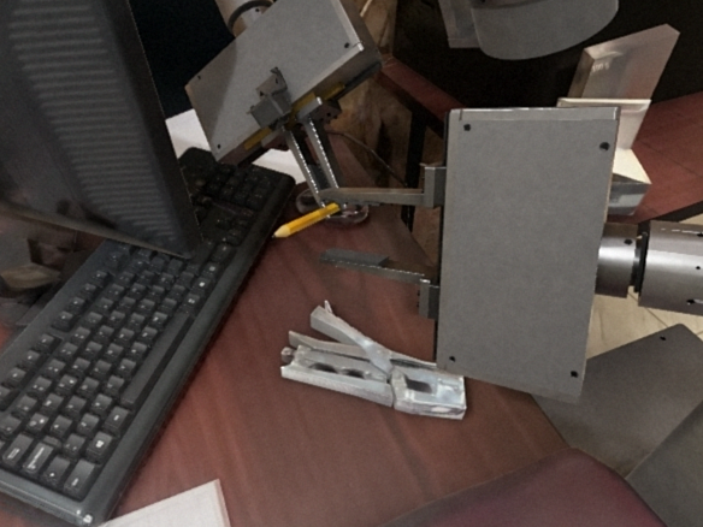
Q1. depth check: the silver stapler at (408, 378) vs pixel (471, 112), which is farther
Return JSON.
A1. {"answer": "silver stapler at (408, 378)"}

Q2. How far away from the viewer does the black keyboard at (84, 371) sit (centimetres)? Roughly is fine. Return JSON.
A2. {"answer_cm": 44}

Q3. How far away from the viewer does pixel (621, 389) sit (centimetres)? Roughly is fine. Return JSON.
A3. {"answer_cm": 88}

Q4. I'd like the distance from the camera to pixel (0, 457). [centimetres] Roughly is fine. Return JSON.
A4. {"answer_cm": 38}

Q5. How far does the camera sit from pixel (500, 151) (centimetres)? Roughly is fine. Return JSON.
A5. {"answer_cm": 29}

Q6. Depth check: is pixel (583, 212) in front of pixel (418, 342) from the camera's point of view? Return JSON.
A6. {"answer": true}

